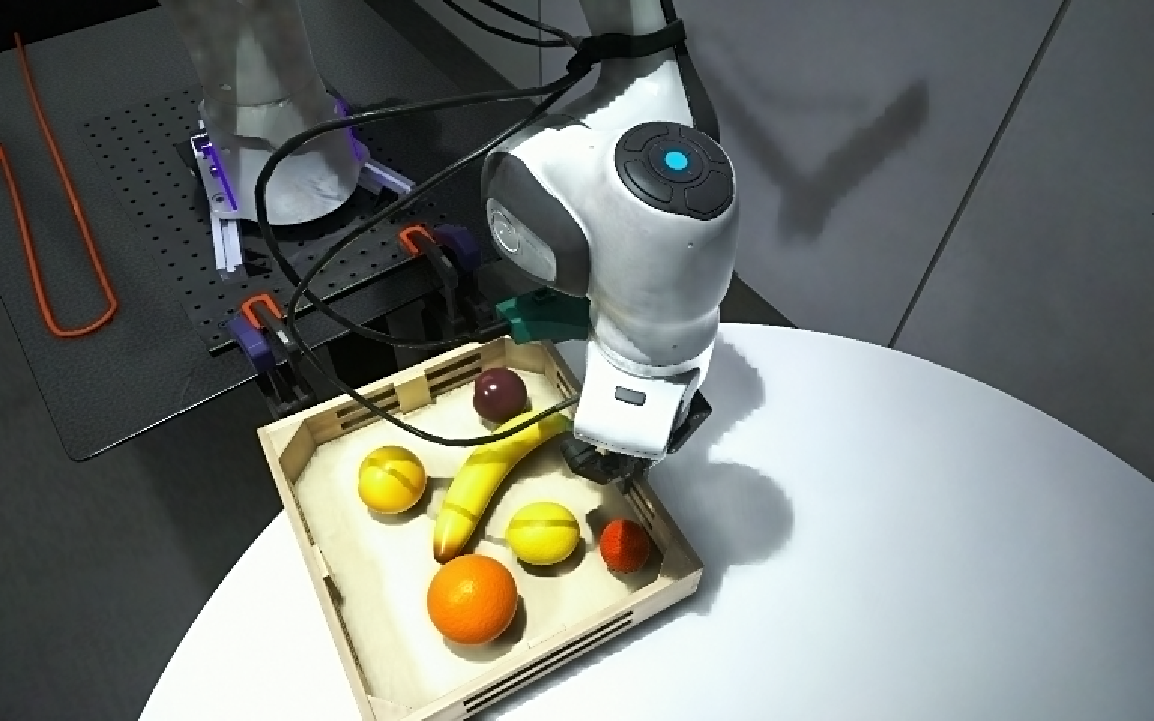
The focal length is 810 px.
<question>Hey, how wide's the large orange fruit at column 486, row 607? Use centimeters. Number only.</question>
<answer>7.1</answer>
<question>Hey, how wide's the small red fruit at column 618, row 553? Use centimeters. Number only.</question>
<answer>4.1</answer>
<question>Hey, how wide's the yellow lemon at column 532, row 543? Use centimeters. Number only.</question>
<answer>6.3</answer>
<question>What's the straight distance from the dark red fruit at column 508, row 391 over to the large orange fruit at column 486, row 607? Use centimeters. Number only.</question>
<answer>21.3</answer>
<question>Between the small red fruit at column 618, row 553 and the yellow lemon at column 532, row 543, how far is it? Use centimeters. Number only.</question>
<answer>7.1</answer>
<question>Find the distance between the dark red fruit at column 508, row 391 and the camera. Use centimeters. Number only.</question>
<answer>75.8</answer>
